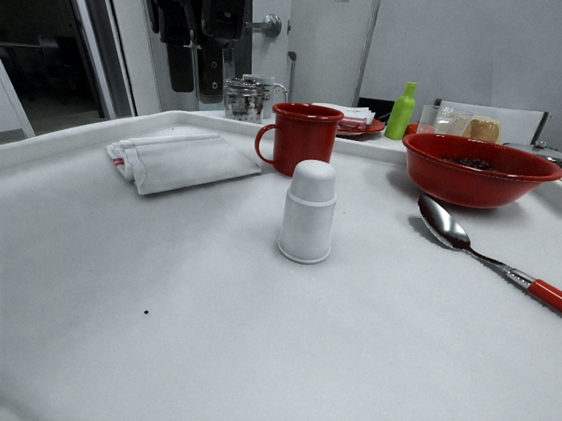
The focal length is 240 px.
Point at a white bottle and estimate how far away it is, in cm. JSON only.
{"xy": [301, 240], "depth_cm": 17.5}
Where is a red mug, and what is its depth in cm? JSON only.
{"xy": [316, 126], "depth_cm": 27.7}
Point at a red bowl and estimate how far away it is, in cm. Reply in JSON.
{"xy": [454, 186], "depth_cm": 26.3}
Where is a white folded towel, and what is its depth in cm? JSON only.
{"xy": [186, 154], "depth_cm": 33.2}
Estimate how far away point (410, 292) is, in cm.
16.9
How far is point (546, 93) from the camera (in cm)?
106.5
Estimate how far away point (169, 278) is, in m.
0.162
